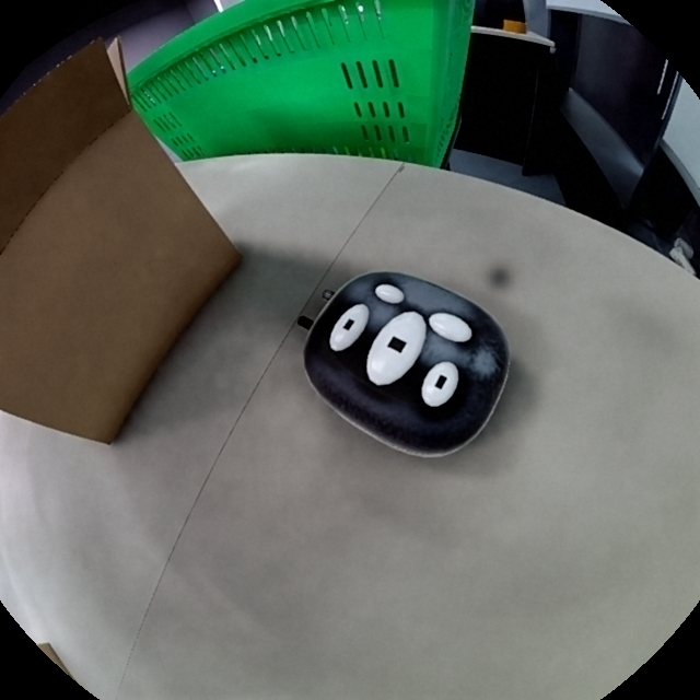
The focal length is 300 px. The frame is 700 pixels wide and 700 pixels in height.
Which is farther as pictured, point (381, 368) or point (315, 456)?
point (315, 456)

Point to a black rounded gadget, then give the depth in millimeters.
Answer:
[434, 403], 75 millimeters

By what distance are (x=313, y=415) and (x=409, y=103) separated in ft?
0.708

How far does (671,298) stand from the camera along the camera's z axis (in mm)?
94

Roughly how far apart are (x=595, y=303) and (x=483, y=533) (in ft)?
0.367

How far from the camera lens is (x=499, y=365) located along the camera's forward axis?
3.06 inches

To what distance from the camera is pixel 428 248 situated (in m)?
0.134

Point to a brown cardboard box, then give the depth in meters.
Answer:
(77, 166), 0.060 meters

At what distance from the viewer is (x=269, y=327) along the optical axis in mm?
133

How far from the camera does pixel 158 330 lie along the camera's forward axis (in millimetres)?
131

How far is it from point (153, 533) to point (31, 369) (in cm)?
9.4

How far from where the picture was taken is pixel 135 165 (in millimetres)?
81

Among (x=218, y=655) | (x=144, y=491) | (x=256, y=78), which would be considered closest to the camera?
(x=218, y=655)

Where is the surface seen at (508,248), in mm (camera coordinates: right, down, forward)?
(78, -50, 126)

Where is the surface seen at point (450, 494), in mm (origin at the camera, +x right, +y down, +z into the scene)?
(34, 50, 90)

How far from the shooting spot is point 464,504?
0.087 m

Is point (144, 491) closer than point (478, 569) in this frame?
No

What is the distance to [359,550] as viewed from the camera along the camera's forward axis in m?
0.087

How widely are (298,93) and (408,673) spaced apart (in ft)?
1.151
